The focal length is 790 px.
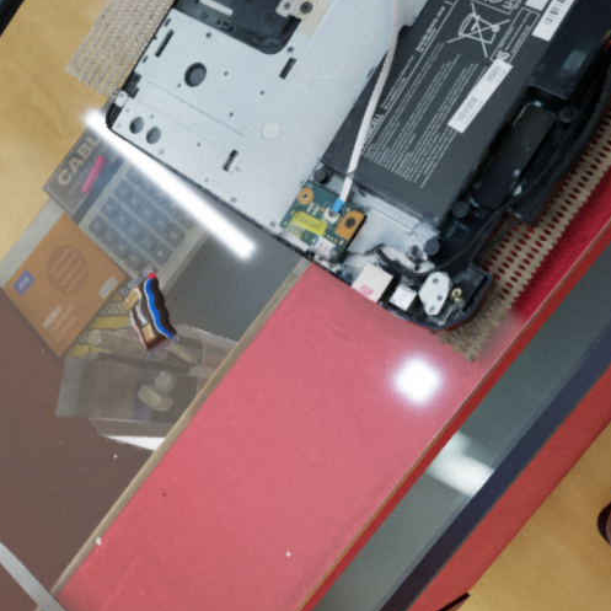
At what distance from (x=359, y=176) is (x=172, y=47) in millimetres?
151

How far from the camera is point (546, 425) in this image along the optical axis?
67.8cm

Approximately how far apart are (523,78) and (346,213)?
97 millimetres

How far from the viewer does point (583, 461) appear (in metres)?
1.137

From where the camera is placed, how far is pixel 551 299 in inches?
13.70

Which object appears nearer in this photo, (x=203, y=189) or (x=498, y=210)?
(x=498, y=210)

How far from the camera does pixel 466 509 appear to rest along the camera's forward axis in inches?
27.25

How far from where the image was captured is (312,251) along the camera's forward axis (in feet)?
1.222

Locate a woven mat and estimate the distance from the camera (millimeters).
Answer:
[521,255], 347 millimeters

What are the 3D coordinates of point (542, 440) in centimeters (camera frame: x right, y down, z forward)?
(20.0, 11.4, 67.7)

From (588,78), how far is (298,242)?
0.150m

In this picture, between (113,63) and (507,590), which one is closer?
(113,63)

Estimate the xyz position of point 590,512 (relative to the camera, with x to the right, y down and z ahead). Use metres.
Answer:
(0.397, 0.287, 1.122)

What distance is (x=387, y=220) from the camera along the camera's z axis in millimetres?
364

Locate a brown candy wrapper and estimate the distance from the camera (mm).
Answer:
[156, 330], 409 mm

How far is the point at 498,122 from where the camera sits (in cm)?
34.3

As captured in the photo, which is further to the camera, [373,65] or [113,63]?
[113,63]

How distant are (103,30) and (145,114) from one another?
0.076 m

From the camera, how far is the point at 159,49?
0.447 metres
